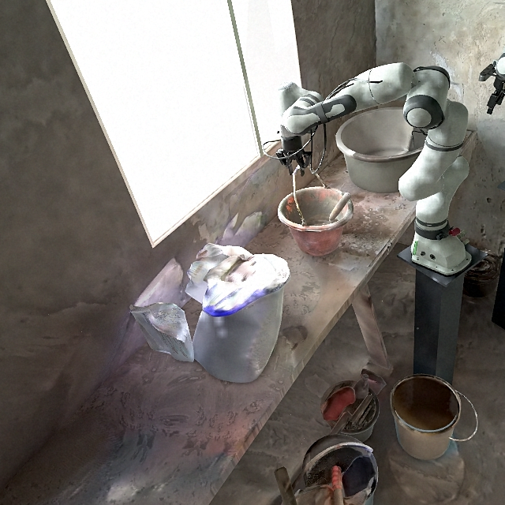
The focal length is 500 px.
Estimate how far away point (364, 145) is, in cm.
250.9
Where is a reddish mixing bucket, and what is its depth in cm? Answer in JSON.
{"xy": [311, 223], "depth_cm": 215.5}
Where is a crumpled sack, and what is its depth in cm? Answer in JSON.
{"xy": [156, 324], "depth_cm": 164.8}
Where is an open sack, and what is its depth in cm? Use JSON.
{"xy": [230, 319], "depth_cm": 166.2}
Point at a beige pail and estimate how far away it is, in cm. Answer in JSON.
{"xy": [428, 432], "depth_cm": 202.4}
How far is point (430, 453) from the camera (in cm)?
217.5
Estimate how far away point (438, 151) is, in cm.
155.0
